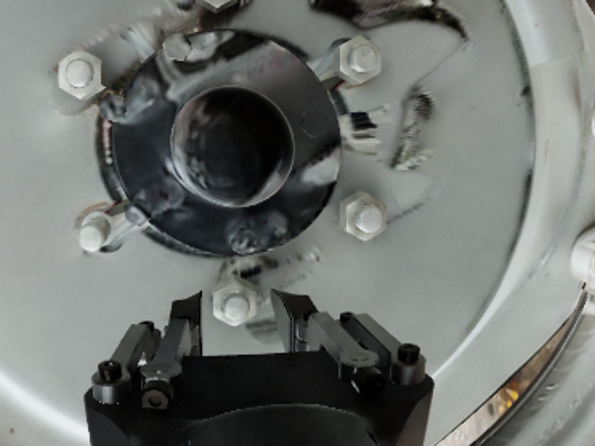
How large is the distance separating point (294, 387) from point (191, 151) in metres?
0.087

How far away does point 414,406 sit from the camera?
117mm

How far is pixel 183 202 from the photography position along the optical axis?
8.01 inches

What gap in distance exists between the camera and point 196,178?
0.561ft

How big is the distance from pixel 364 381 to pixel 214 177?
0.088 meters

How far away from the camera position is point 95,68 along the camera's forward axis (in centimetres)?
19.2

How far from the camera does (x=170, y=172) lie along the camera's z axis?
19.9 centimetres

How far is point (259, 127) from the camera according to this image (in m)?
0.167

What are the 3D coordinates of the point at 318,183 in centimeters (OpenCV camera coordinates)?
(0.9, -1.7, 21.2)

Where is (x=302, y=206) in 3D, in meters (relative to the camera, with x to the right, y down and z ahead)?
(0.002, -0.007, 0.213)

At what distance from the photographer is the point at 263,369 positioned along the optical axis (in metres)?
0.135

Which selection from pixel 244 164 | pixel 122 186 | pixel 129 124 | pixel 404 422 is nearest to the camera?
pixel 404 422

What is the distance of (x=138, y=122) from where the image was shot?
0.193 meters

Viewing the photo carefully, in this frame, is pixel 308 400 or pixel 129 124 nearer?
pixel 308 400

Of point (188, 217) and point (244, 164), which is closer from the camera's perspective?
point (244, 164)

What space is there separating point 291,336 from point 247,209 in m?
0.058
